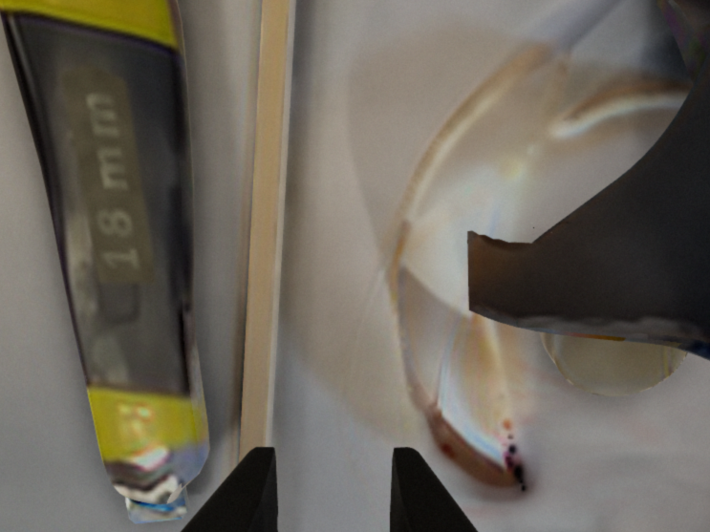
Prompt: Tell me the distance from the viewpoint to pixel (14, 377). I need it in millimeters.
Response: 219 millimeters

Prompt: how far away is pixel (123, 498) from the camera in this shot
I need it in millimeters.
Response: 223 millimeters

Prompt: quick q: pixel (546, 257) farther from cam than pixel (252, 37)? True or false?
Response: False

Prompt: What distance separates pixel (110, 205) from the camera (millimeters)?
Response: 193 millimeters

